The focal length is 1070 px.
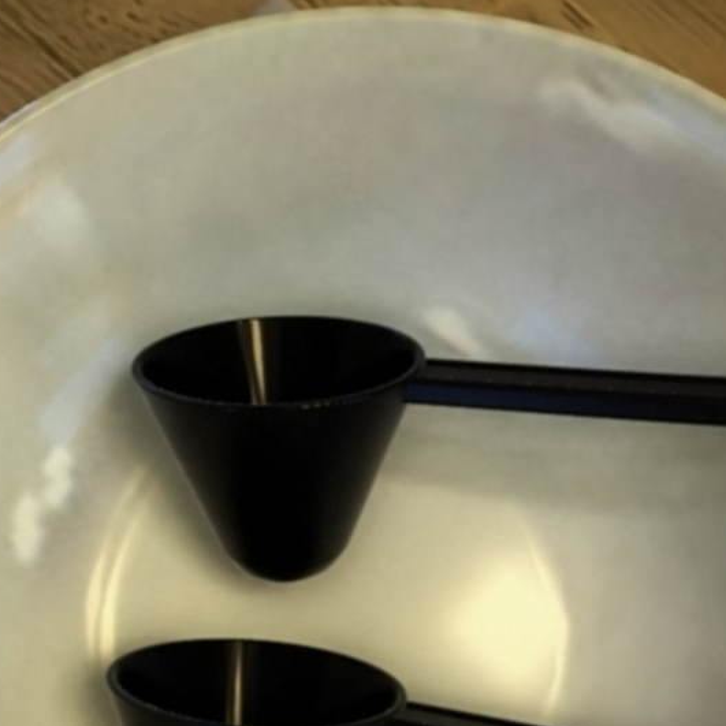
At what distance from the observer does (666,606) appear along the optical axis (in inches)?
5.82

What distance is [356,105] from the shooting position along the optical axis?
0.439ft

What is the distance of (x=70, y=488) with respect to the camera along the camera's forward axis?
0.142 m

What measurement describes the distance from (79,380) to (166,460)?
0.055ft

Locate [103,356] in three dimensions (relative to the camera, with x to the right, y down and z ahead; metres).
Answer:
(-0.035, -0.001, 0.142)

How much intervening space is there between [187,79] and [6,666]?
0.076 m

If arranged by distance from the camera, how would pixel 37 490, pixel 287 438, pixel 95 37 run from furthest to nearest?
pixel 95 37 → pixel 37 490 → pixel 287 438

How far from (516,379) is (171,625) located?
0.058 meters

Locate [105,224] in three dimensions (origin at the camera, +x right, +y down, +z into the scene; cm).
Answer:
(-3.2, -1.7, 13.3)

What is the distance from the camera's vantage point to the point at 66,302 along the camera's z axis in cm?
13.5

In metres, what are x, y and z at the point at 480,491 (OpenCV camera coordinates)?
(0.017, 0.018, 0.154)

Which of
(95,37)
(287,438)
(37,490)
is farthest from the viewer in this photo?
(95,37)

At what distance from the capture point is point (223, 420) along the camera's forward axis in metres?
0.117

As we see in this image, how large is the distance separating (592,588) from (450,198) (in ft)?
0.187

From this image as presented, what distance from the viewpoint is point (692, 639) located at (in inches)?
5.71

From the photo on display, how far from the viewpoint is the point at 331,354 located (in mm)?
148

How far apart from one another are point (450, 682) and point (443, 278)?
5.6 centimetres

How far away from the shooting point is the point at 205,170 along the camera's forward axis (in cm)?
13.5

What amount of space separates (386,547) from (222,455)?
3.8cm

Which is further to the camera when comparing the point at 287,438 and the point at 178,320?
the point at 178,320

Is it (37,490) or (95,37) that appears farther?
(95,37)

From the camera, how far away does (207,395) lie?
144 millimetres
